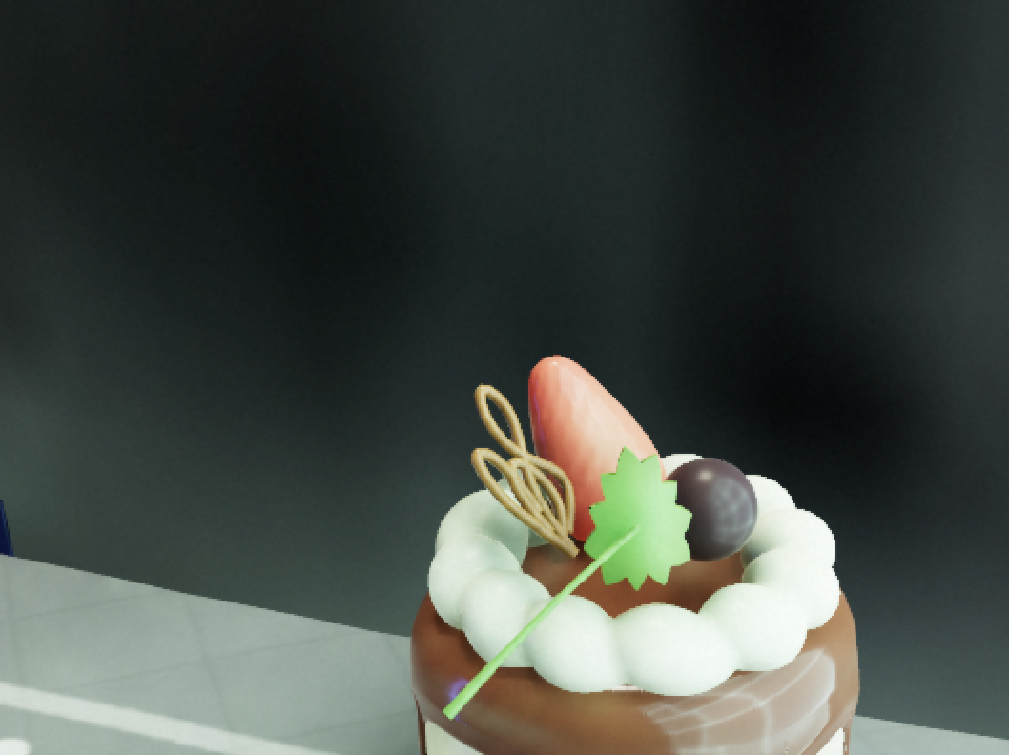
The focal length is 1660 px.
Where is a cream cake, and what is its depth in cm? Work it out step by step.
Pixel: (607, 601)
Edges: (414, 623), (850, 732)
Span in the image = √((850 − 414)² + (732 − 623)²) = 449 px
Actual span ≈ 6.3 cm
Distance = focal length × actual span ÷ span in the image = 1660 × 6.3 ÷ 449 = 23.3 cm
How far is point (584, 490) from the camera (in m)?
0.241
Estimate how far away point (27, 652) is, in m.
0.327
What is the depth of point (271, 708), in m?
0.304
